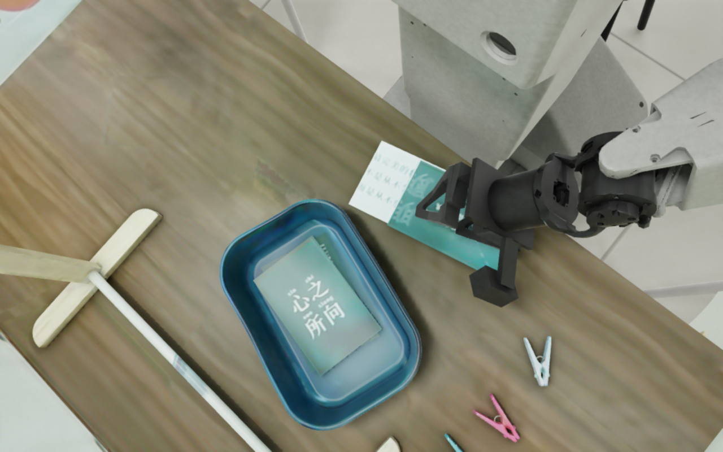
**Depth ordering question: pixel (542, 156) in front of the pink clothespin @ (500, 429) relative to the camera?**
No.

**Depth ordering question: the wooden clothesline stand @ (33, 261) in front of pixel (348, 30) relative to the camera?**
Yes.

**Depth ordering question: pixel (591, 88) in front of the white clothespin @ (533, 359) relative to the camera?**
No.

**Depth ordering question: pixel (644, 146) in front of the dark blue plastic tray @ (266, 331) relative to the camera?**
Yes.

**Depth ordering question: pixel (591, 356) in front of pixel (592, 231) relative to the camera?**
No.

